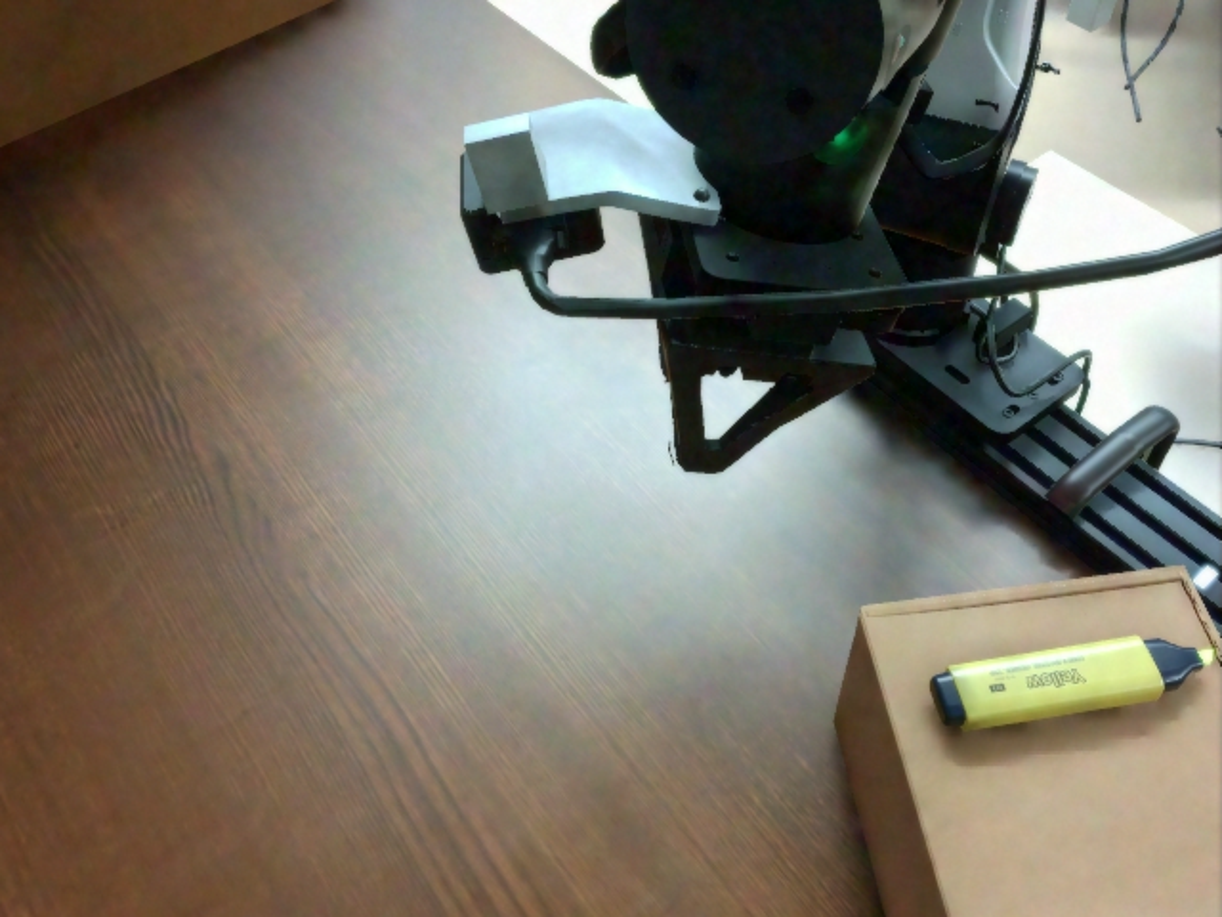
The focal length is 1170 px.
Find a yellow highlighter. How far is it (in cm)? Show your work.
Location: (1005, 679)
Edge pixels: (933, 702), (1212, 657)
Apparent size = sqrt((1212 - 933)^2 + (702 - 657)^2) = 283 px
True size: about 11.0 cm
Distance from the camera = focal length * true size / apparent size = 1170 * 11.0 / 283 = 45.5 cm
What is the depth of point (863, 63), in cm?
23.8
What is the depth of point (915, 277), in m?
0.608
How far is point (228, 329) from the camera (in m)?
0.727
